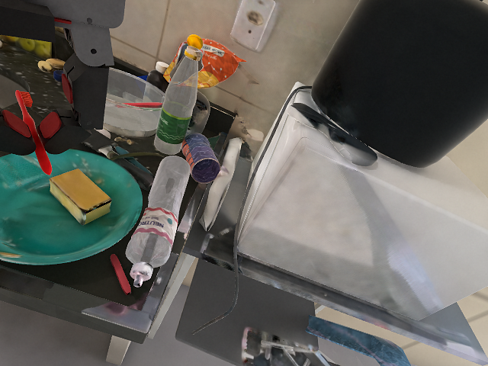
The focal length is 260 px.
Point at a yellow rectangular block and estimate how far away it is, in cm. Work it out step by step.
Pixel: (69, 191)
Opposite edges: (60, 174), (100, 216)
Size in pixels = sqrt((100 - 60)**2 + (216 - 174)**2) = 58 px
Real size ~ 9.0 cm
Distance from the camera = focal length * real size / size in pixels = 260 * 9.0 / 58 = 40.3 cm
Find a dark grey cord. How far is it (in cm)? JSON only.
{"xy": [236, 289], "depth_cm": 51.5}
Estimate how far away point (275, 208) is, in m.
0.453
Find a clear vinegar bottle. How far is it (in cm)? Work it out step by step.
Pixel: (171, 117)
Opposite edges: (166, 154), (190, 59)
Size in pixels = sqrt((190 - 166)**2 + (154 - 59)**2) = 98 px
Real size ~ 21.3 cm
Distance from the camera = focal length * real size / size in pixels = 260 * 21.3 / 98 = 56.5 cm
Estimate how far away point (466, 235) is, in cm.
43.2
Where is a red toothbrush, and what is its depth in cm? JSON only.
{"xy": [46, 168], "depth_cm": 31.4}
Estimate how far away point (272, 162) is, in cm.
52.3
